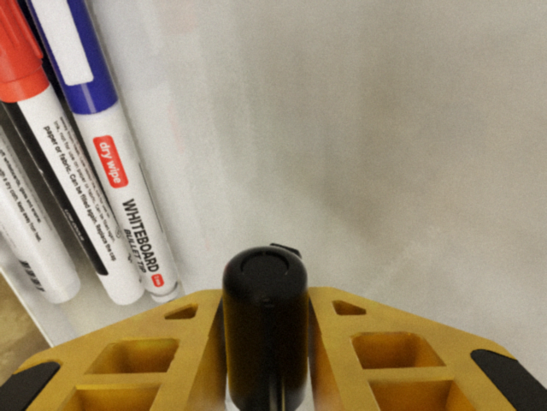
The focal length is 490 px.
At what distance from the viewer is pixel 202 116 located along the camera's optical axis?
13.7cm

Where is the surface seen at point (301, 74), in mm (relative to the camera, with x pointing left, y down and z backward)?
(-6, -26, -99)

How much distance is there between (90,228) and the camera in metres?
0.175

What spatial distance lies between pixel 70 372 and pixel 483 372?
5.5cm

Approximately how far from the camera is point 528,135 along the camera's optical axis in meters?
0.071

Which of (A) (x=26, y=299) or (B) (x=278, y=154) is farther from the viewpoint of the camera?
(A) (x=26, y=299)

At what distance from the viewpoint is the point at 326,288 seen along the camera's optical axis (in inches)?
3.60

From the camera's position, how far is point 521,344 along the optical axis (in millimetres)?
93

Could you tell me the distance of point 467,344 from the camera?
0.070 metres

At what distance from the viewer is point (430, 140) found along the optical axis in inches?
3.30

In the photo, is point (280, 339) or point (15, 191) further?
point (15, 191)

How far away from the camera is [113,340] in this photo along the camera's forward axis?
0.244 ft

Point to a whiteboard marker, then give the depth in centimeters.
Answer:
(34, 238), 16.1 centimeters

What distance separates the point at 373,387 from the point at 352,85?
5.3 centimetres

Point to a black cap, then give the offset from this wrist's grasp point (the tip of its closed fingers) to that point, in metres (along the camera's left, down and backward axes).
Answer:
(274, 360), offset (-0.002, 0.007, 0.013)

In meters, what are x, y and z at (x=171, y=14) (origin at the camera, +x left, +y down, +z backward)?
(0.026, -0.048, -0.121)

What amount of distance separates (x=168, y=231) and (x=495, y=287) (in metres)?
0.146

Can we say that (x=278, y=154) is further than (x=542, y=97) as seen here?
Yes
